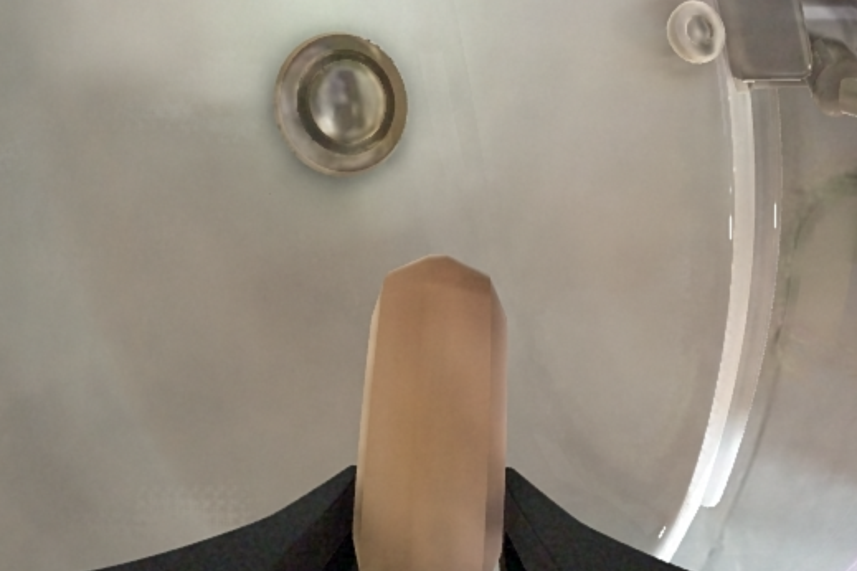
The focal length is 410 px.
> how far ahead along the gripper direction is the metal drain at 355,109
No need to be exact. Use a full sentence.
The forward offset of the metal drain at 355,109 from the gripper's fingertips along the gripper's axis is 0.09 m.
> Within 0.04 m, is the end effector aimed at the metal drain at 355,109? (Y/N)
N
